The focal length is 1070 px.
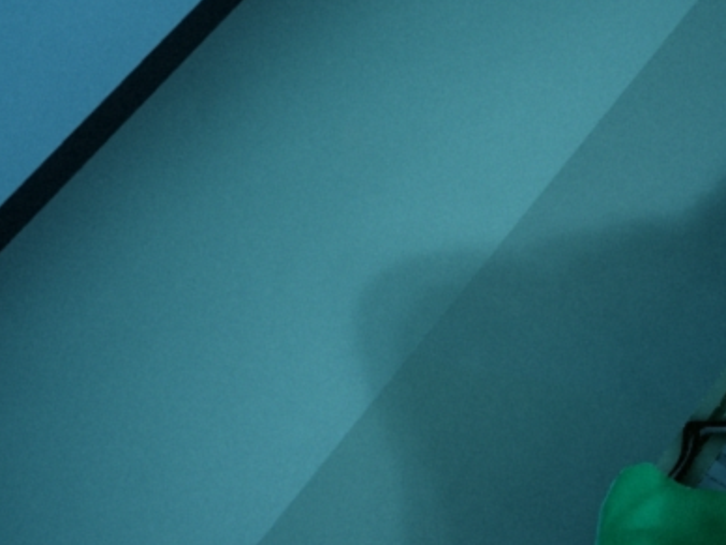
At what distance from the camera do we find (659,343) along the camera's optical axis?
188.8 cm

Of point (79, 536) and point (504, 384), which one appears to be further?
point (79, 536)

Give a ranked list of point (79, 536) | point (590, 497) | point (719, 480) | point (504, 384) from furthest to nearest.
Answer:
point (79, 536) > point (504, 384) > point (590, 497) > point (719, 480)

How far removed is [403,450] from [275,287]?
470 mm

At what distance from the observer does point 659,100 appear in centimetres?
214.4

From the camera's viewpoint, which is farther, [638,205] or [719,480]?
[638,205]

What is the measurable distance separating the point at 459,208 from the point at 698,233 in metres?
0.483

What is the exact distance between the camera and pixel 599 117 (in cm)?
216.9

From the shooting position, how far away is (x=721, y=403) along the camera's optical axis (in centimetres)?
104.7

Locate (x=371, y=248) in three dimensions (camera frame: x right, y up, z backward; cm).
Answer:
(1.8, 5.0, -218.7)

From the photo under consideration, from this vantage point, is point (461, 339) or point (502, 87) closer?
point (461, 339)

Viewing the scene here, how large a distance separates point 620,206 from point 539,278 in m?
0.215

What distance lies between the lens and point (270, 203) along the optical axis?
2326 mm

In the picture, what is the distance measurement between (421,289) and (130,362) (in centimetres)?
62.6

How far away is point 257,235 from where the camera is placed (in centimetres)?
229.5

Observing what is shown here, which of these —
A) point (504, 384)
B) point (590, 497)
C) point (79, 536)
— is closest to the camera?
point (590, 497)

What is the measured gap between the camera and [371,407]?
2.009 metres

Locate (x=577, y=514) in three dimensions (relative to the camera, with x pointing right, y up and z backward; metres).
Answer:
(0.364, -0.411, -1.786)

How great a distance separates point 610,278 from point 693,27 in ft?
2.029

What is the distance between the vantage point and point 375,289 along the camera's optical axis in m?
2.135

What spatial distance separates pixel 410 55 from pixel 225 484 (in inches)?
40.71

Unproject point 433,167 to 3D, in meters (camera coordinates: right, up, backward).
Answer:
(0.148, 0.220, -2.238)

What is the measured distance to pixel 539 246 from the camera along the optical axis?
2.065 m
